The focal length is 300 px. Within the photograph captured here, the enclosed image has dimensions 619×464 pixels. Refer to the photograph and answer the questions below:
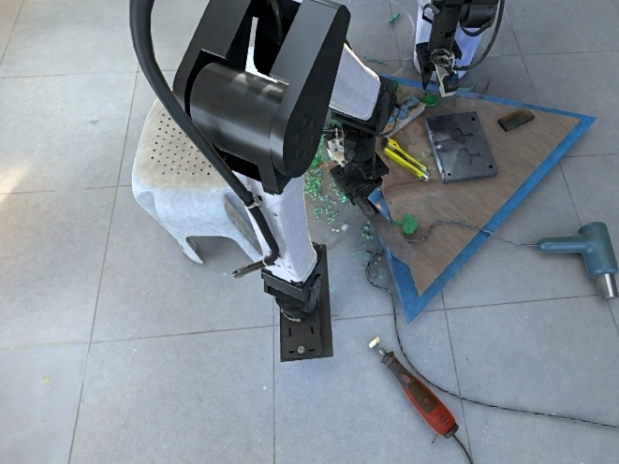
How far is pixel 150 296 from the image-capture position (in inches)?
30.74

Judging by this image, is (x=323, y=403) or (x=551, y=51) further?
(x=551, y=51)

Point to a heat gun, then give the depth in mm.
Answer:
(589, 244), 601 mm

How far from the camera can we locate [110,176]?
962 millimetres

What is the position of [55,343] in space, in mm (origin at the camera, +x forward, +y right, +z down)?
(764, -534, 264)

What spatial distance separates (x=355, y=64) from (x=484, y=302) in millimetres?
573

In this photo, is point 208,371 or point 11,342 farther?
point 11,342

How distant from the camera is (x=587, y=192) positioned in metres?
0.712

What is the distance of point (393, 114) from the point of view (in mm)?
835

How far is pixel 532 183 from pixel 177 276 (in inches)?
35.95

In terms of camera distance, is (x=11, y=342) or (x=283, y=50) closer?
(x=283, y=50)

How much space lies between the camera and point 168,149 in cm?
68.1

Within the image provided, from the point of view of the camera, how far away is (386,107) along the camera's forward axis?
460 millimetres

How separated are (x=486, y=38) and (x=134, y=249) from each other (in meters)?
1.231

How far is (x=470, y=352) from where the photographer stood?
58.5 centimetres

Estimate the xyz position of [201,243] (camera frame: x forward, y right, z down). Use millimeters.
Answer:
(825, -244, 47)

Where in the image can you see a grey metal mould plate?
(463, 151)

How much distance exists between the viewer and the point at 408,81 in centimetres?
92.1

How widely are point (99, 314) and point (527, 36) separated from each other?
58.52 inches
